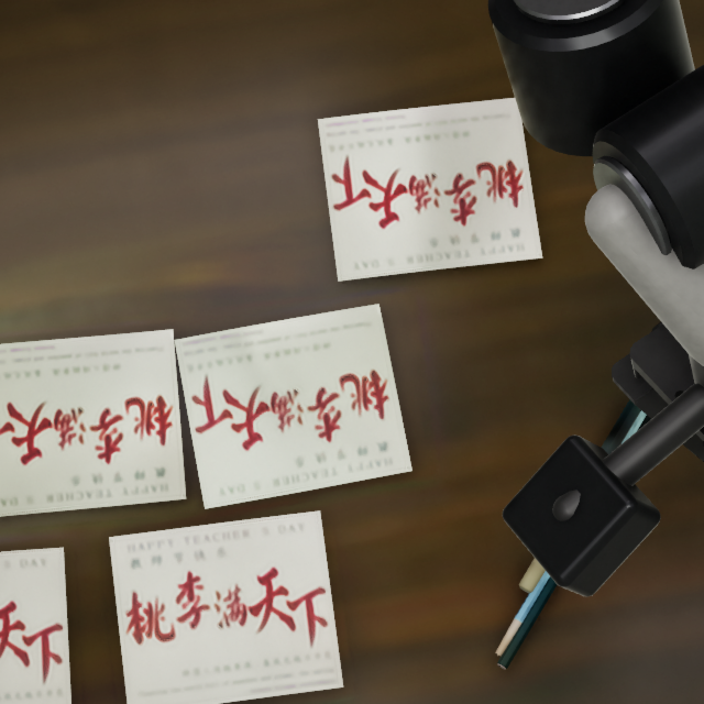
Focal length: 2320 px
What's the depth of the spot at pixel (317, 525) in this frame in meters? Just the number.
1.18
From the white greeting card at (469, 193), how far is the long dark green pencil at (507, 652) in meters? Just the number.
0.24
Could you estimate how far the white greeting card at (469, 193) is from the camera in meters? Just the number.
1.22
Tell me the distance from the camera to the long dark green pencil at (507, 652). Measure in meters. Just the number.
1.16
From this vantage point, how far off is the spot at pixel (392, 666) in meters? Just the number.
1.16
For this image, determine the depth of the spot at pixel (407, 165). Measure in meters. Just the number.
1.23
